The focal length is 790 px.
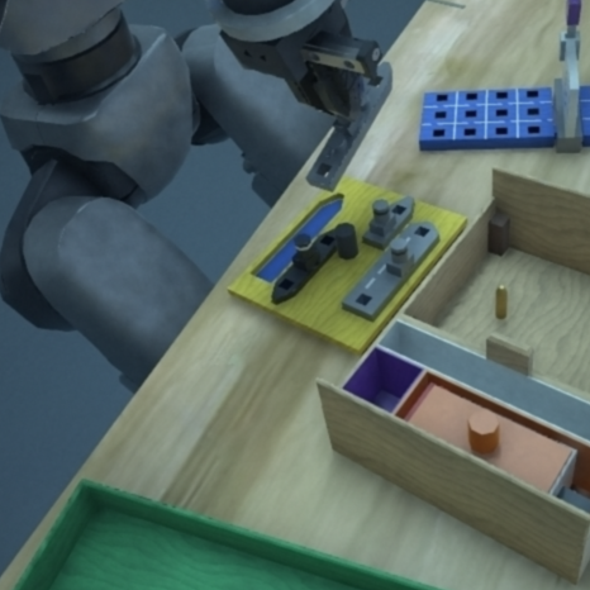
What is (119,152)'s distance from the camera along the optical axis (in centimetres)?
58.5

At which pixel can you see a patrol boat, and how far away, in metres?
(403,212), 0.523 metres

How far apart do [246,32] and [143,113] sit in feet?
0.819

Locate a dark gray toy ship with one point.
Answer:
(317, 253)

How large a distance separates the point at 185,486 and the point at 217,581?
6.6 cm

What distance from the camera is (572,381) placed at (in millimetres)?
418

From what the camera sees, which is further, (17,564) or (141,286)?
(141,286)

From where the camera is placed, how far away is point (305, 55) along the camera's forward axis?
0.382 metres

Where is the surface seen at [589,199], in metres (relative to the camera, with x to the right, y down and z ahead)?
(0.160, -0.052, 0.428)

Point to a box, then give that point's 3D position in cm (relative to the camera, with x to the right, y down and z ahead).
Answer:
(557, 338), at (14.6, 2.4, 43.9)

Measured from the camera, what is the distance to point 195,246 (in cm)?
156.2

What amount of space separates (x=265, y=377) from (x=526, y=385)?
0.150 meters

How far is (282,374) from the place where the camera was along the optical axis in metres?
0.459

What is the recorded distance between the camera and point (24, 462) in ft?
4.190

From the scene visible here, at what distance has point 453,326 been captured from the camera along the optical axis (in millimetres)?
457

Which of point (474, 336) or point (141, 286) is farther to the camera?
point (141, 286)

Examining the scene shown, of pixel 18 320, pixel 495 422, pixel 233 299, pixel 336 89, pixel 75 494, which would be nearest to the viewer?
pixel 495 422

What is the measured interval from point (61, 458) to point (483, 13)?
93.9cm

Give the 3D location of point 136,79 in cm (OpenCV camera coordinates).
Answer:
(-11.8, -16.1, 58.9)

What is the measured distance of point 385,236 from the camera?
0.503 m
